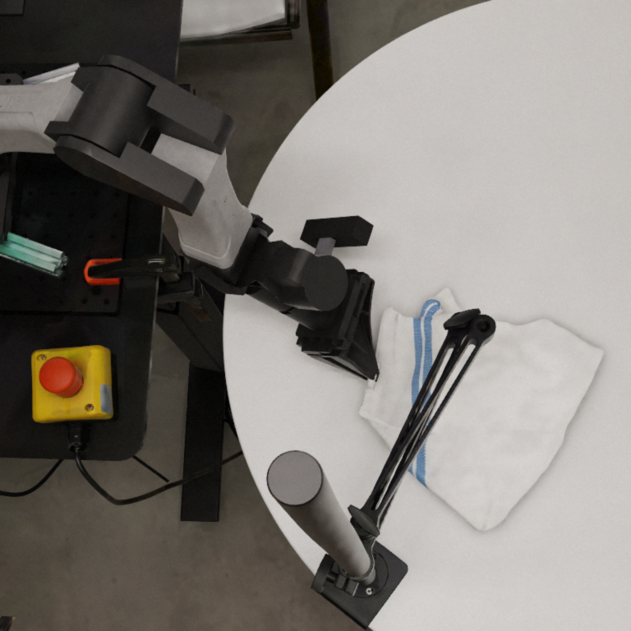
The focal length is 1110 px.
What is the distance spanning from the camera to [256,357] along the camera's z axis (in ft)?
4.429

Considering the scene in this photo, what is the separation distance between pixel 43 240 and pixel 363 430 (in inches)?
16.88

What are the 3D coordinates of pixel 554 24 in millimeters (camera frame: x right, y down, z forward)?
(310, -378, 1445)

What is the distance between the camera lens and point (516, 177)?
1.389 m

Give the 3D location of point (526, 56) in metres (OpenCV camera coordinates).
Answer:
(0.272, -0.334, 1.436)

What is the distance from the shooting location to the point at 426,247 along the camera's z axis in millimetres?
1373

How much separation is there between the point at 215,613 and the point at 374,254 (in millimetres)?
869

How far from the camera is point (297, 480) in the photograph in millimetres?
529

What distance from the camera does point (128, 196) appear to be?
4.108ft

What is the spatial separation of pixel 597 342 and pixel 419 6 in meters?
1.162

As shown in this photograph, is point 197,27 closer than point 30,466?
Yes

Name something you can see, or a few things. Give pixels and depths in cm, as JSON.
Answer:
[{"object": "black clamp stand", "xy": [299, 481], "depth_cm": 52.9}, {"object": "yellow emergency stop box", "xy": [60, 379], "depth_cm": 110.2}]

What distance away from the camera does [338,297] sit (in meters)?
1.143

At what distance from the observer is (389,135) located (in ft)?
4.656

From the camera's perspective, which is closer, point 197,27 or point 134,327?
point 134,327

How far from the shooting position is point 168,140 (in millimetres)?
964

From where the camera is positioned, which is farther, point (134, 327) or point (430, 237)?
point (430, 237)

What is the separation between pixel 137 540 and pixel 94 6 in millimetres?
1024
